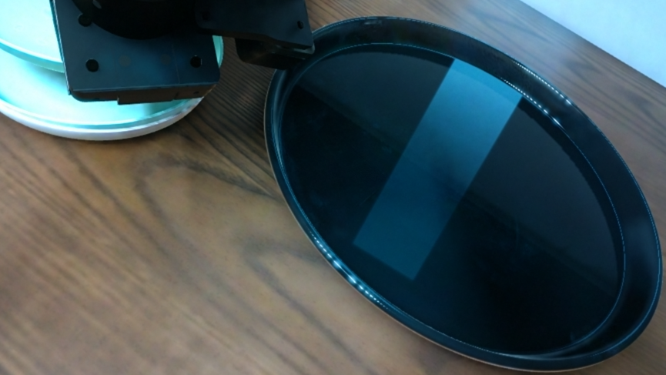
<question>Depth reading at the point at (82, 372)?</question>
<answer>approx. 24.6 cm</answer>
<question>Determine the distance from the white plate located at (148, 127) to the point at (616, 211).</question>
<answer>approx. 42.6 cm</answer>
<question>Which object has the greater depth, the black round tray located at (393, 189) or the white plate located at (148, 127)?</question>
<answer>the black round tray</answer>
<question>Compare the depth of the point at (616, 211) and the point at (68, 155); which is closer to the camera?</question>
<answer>the point at (68, 155)</answer>
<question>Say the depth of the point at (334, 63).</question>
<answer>approx. 46.3 cm</answer>
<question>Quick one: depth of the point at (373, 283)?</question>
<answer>approx. 33.3 cm</answer>
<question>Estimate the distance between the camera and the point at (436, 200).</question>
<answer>approx. 40.0 cm</answer>
